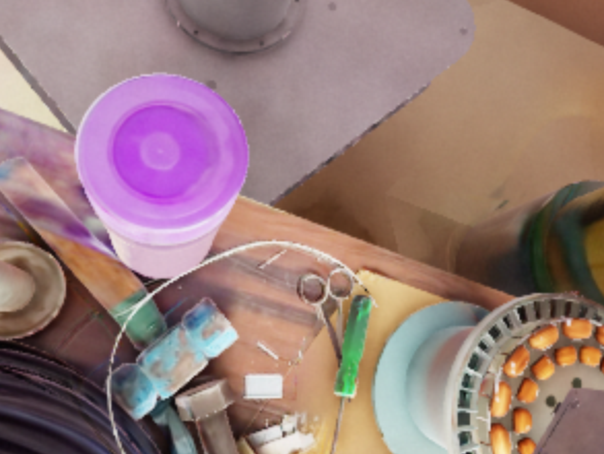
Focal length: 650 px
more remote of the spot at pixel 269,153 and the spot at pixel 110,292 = The spot at pixel 269,153
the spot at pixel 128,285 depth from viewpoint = 502 mm
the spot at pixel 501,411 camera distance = 372 mm
